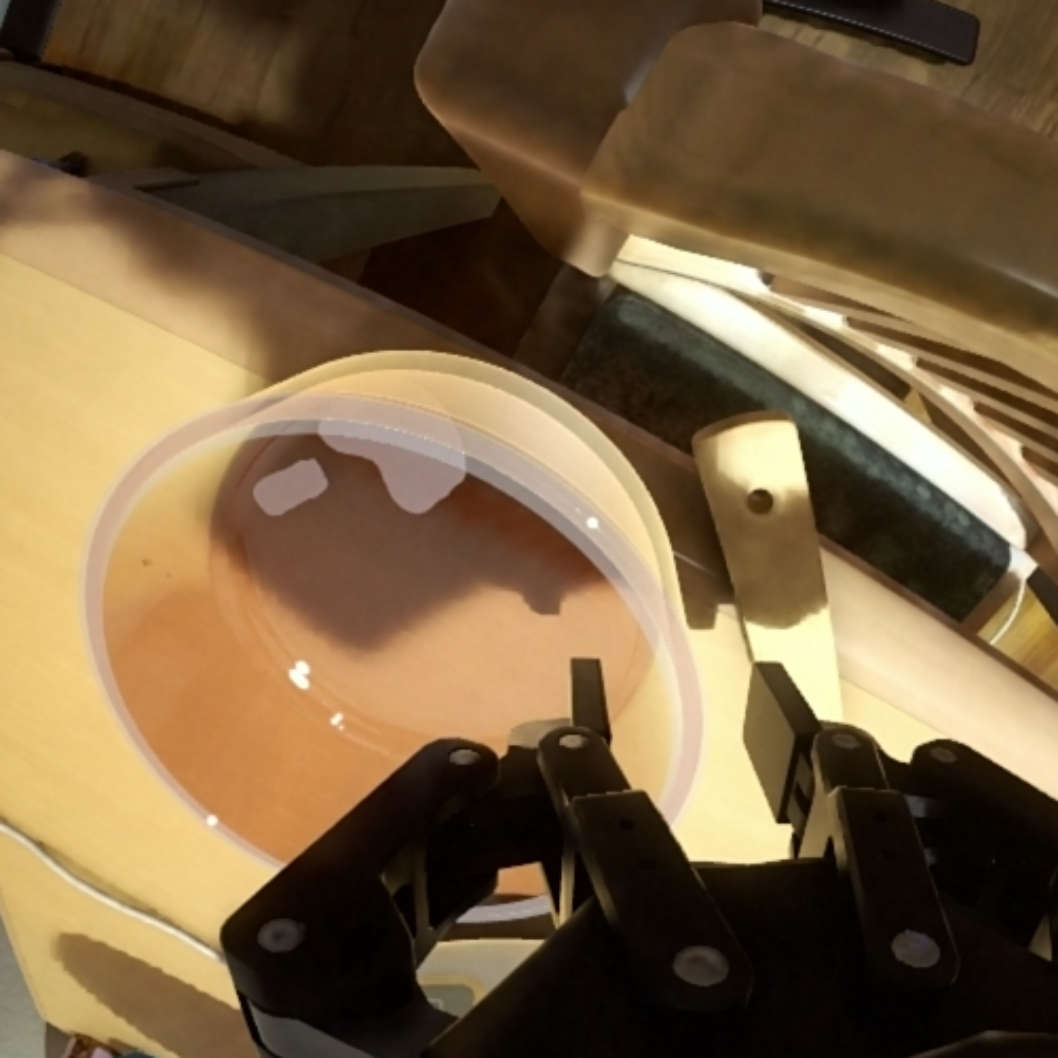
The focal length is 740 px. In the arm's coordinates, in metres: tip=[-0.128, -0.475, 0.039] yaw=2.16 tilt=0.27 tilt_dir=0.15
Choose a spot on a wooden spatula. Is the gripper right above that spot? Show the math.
Wooden spatula: pixel (788, 583)
Going straight down, the gripper lands at: (671, 615)
Gap right in the picture ≈ 0.031 m
Gap up in the picture ≈ 0.013 m
Picture right, in the arm's axes = (cos(yaw), sin(yaw)) = (cos(2.16), sin(2.16)) = (-0.556, 0.831)
Picture up, in the arm's axes = (-sin(yaw), cos(yaw)) = (-0.831, -0.556)
Move = gap right * picture right + gap up * picture up = 0.031 * (-0.556, 0.831) + 0.013 * (-0.831, -0.556) = (-0.028, 0.019) m
New position = tip + move = (-0.128, -0.475) + (-0.028, 0.019) = (-0.156, -0.456) m
Length of the move = sqrt((-0.028)^2 + 0.019^2) = 0.034 m
Lined up (within 0.02 m)? 0.034 >= 0.02, so no
